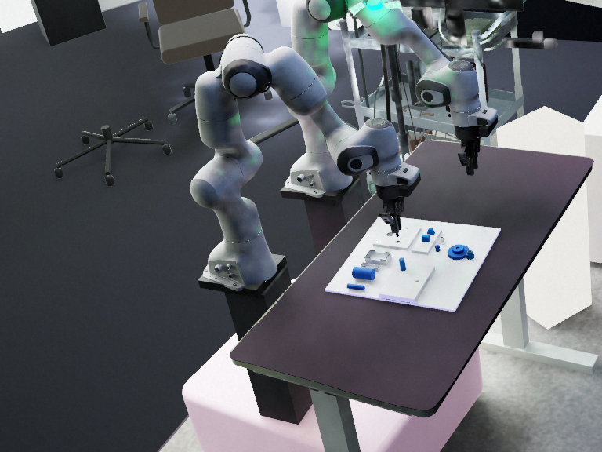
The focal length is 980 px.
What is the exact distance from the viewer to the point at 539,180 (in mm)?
2991

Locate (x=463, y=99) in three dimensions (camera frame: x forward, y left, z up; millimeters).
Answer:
(2757, -458, 357)

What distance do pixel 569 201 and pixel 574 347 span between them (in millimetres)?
885

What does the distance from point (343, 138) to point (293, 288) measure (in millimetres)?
453

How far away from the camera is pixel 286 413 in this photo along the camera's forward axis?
3036 millimetres

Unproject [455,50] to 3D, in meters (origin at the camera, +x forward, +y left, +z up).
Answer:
(3.999, -0.629, 0.716)

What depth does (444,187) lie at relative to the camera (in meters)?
3.068

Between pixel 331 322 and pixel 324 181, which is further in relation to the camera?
pixel 324 181

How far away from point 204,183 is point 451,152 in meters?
1.019

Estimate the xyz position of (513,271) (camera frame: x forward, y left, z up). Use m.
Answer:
(2.636, -0.571, -0.124)

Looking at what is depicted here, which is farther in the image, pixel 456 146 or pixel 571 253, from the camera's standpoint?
pixel 571 253

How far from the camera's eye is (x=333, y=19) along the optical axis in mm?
2742

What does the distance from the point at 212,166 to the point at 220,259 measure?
1.043ft

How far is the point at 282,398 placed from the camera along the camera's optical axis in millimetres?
3000

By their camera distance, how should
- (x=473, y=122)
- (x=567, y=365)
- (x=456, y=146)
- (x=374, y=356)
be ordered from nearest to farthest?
(x=374, y=356) < (x=473, y=122) < (x=456, y=146) < (x=567, y=365)

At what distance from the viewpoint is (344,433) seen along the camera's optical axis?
2.493 m

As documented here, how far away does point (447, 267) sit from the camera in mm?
2700

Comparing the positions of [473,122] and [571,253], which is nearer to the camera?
[473,122]

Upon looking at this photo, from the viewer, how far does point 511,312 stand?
11.481ft

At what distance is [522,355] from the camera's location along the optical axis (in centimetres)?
357.4

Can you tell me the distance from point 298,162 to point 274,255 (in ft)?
1.350

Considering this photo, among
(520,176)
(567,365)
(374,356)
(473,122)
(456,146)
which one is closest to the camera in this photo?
(374,356)

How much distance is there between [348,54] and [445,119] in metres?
0.520
